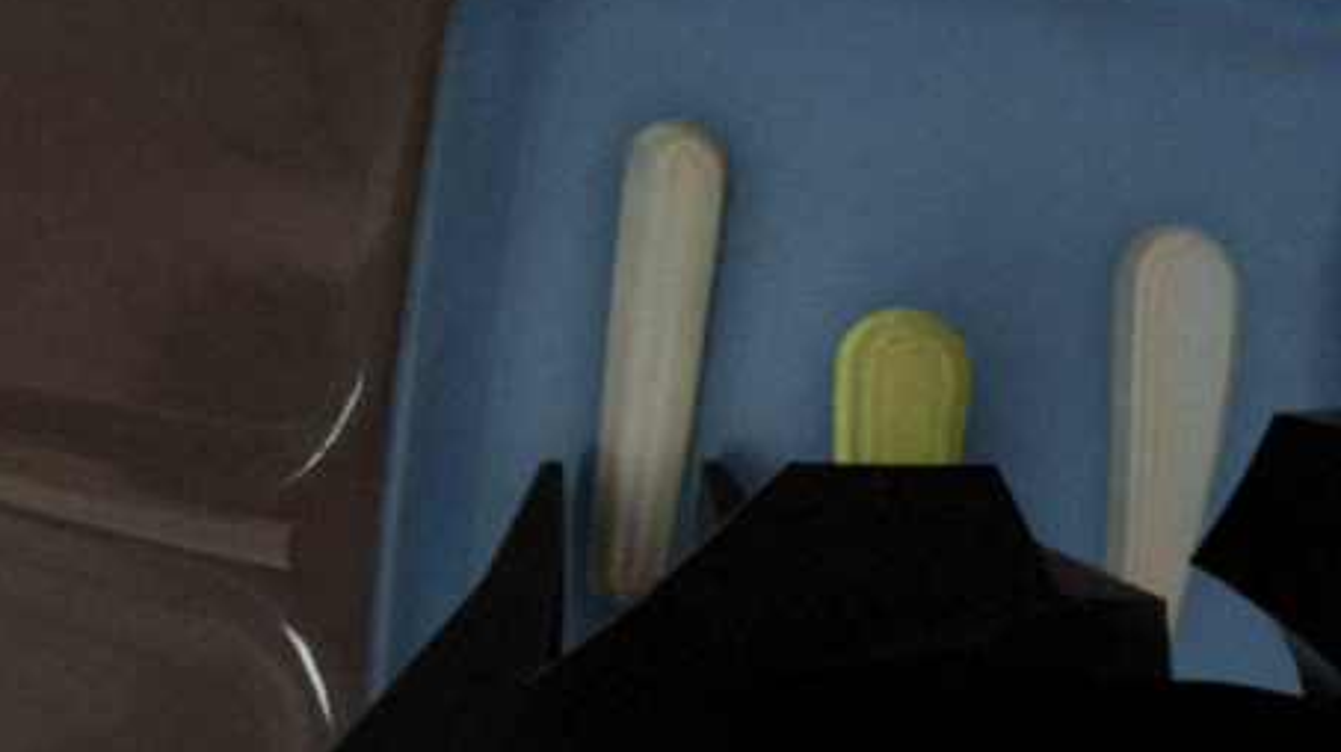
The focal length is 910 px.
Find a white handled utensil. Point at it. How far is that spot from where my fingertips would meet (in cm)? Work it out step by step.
Where the fingertips would meet: at (631, 488), depth ≈ 13.9 cm
White handled utensil: at (649, 309), depth ≈ 14.6 cm
Forward = object depth - fingertip depth = 14.6 - 13.9 = 0.7 cm
Right of the fingertips ≈ 0.3 cm
Down from the fingertips ≈ -2.8 cm
Straight-line distance = sqrt(forward^2 + right^2 + down^2) = sqrt(0.7^2 + 0.3^2 + (-2.8)^2) = 2.9 cm
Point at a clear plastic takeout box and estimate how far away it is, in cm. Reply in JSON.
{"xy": [16, 170], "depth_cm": 17.6}
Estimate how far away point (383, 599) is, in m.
0.144
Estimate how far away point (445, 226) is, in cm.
15.0
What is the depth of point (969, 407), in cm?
14.3
